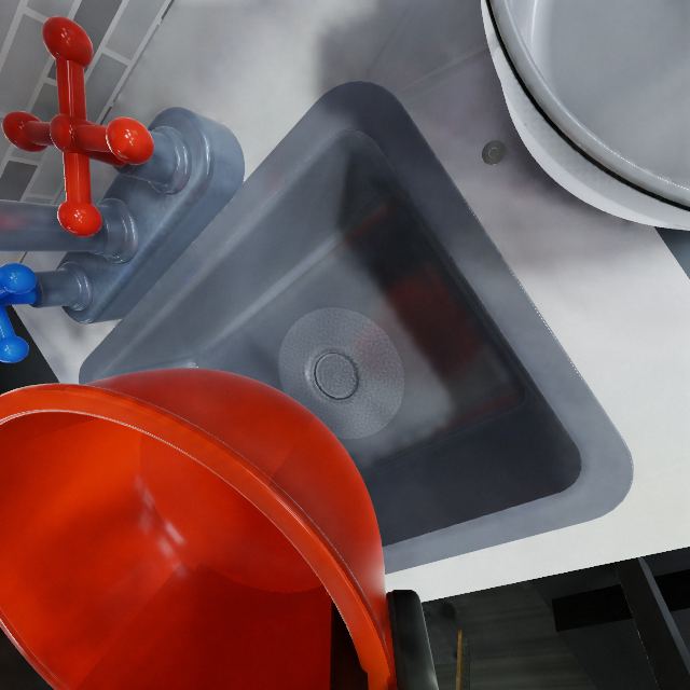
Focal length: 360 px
Forward distance along the gripper's axis, fingertips to the red faucet handle at (81, 136), in cm? No need to be exact. Number only. 6
gripper to the red faucet handle at (81, 136): go left or go right? left
What vertical correction in the tool frame aligns the tool tip with the red faucet handle at (81, 136), in cm? No need to be exact. 11 up
